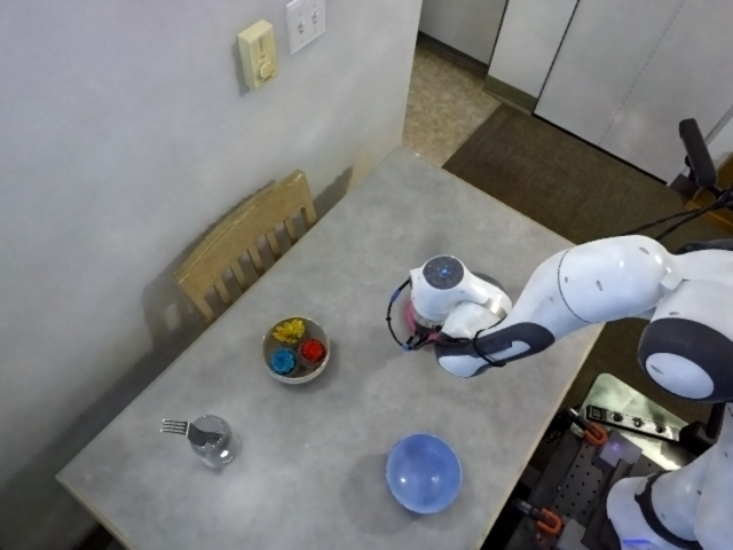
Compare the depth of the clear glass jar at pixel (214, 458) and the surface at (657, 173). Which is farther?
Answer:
the surface at (657, 173)
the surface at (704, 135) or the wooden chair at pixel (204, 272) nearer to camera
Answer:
the wooden chair at pixel (204, 272)
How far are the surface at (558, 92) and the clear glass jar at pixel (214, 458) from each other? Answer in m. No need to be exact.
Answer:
2.4m
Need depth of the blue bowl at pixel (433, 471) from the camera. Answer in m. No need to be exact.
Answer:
1.1m
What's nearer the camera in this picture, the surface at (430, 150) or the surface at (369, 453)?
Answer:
the surface at (369, 453)
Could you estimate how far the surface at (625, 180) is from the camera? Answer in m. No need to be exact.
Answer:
2.6m
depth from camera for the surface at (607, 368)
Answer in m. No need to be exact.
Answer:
2.1m
